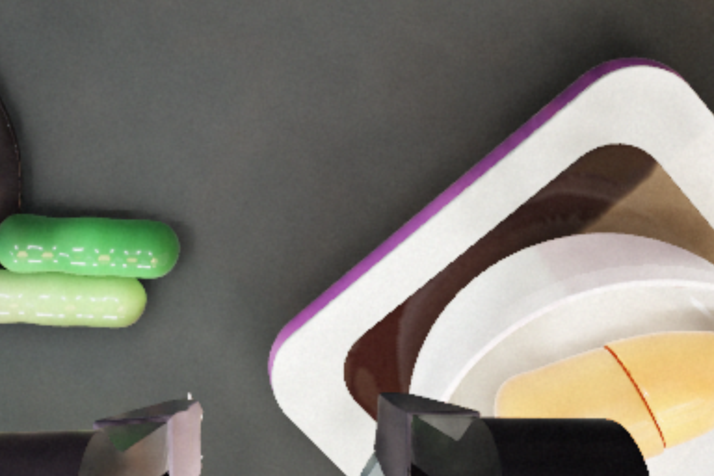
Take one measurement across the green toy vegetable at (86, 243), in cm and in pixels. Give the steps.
True span ~ 1.9 cm
Opposite edges: (85, 274), (87, 217)
Span in the image = sqrt((87 - 85)**2 + (274 - 217)**2) = 57 px
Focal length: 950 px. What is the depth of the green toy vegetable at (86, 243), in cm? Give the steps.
Depth = focal length * true span / span in the image = 950 * 1.9 / 57 = 31.7 cm
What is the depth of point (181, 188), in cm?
31.4
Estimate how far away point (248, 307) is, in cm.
32.5
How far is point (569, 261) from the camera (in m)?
0.25
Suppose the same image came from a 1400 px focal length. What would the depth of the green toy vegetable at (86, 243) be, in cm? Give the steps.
Depth = focal length * true span / span in the image = 1400 * 1.9 / 57 = 46.7 cm
